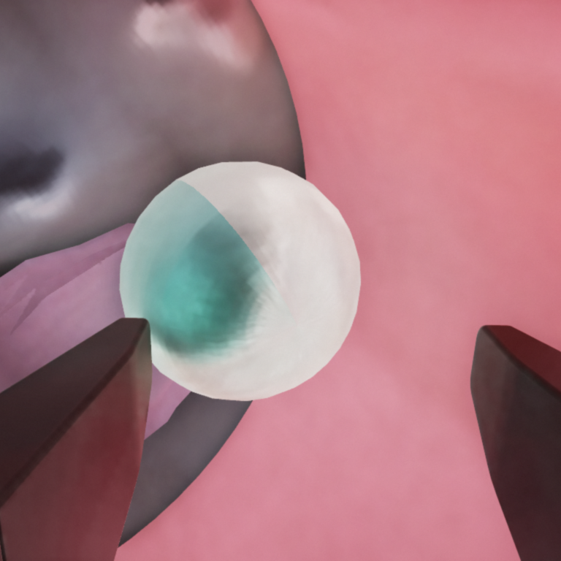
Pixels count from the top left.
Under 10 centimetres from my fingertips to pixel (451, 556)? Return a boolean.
True
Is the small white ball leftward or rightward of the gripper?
Left.
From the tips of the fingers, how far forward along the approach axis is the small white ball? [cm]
0.6 centimetres.
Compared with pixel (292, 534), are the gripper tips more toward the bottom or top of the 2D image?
Top.
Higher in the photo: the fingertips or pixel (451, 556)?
The fingertips.
